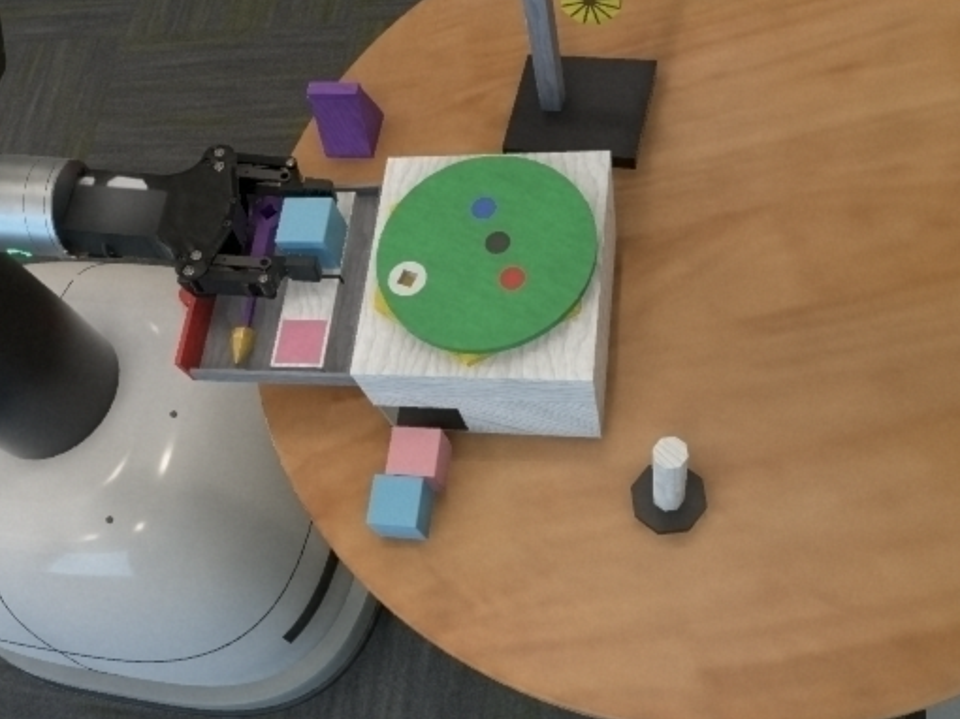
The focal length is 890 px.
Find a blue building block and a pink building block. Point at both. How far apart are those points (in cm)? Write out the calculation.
Blue building block: at (400, 495), depth ≈ 50.6 cm
Pink building block: at (428, 448), depth ≈ 51.3 cm
Gap in the image plane ≈ 3.1 cm
Depth gap = 51.3 - 50.6 = 0.7 cm
Total distance = √(gap in the image plane² + depth gap²) = √(3.1² + 0.7²) = 3.2 cm
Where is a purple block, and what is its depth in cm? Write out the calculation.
Position in the image: (343, 115)
Edge pixels: (345, 83), (345, 158)
Size in pixels = 158 - 83 = 75 px
Actual size ≈ 5.4 cm
Distance from the camera = focal length × actual size / size in pixels = 890 × 5.4 / 75 = 64.1 cm
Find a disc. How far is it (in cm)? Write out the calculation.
Position in the image: (496, 258)
Edge pixels: (387, 304), (588, 203)
Size in pixels = √((588 - 387)² + (304 - 203)²) = 225 px
Actual size ≈ 12.0 cm
Distance from the camera = focal length × actual size / size in pixels = 890 × 12.0 / 225 = 47.5 cm
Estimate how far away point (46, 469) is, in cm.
97.1
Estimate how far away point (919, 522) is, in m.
0.473
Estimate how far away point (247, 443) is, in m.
1.010
